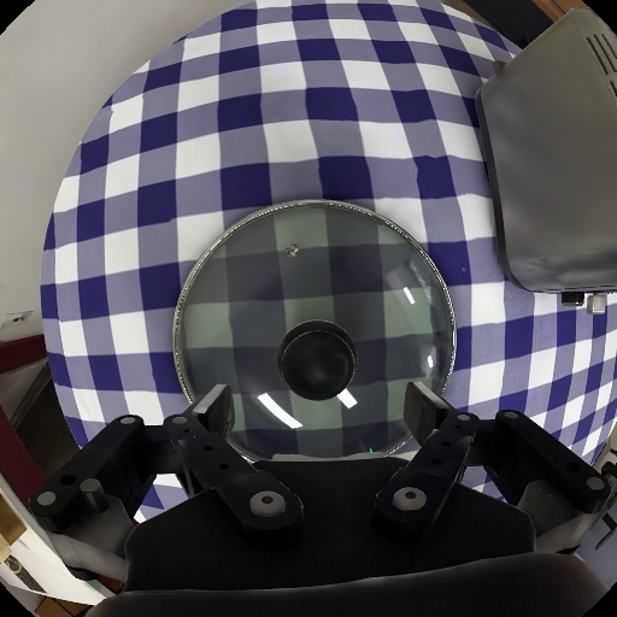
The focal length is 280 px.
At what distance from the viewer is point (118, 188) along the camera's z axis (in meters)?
0.223

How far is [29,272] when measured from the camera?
0.450 meters

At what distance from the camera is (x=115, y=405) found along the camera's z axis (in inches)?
9.55

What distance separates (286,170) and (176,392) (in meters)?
0.225

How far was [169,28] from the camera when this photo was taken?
0.762ft

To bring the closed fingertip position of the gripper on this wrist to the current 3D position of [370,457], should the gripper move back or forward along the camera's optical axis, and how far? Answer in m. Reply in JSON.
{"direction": "back", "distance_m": 0.076}

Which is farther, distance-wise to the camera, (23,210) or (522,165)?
(23,210)

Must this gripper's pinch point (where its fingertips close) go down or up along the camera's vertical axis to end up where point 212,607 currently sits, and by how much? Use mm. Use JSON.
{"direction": "up", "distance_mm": 24}

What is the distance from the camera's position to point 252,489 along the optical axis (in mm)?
46

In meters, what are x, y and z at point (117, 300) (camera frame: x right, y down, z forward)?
(-0.186, -0.008, 0.233)

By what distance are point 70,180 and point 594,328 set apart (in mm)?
673

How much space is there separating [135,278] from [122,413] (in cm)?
14.5

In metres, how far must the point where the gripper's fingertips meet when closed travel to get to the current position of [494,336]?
0.201

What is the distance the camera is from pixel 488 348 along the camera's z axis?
238 millimetres

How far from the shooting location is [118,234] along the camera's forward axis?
228mm

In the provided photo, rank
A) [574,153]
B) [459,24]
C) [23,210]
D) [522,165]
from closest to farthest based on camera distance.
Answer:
[574,153]
[522,165]
[459,24]
[23,210]

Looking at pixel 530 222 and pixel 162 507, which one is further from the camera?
pixel 162 507

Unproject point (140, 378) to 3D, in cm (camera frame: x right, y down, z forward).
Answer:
(-16.5, 6.9, 24.0)

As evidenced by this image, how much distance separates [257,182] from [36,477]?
2.846 ft

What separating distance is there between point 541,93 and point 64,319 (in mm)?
496

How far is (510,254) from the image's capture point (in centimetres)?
20.5

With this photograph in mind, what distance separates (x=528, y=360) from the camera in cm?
23.9

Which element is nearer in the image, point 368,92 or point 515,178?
point 515,178

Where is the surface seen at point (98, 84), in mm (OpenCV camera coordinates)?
(-313, -333, 244)

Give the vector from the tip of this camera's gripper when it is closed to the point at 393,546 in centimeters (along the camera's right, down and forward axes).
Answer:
(1.0, -0.2, -10.8)

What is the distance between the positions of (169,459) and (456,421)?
10.0 cm

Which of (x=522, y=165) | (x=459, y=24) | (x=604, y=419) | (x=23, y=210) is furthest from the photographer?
(x=23, y=210)
